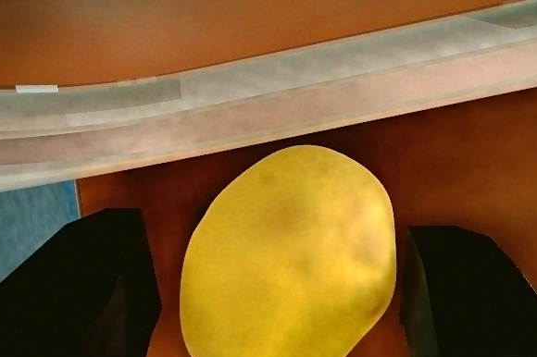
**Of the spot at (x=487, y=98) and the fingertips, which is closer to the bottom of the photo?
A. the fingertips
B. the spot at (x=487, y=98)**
A

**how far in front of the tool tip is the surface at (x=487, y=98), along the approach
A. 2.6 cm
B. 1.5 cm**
A

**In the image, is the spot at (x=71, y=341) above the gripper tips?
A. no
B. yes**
A

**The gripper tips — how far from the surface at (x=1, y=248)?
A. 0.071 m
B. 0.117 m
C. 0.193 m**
C

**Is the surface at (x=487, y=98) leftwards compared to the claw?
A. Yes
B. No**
B

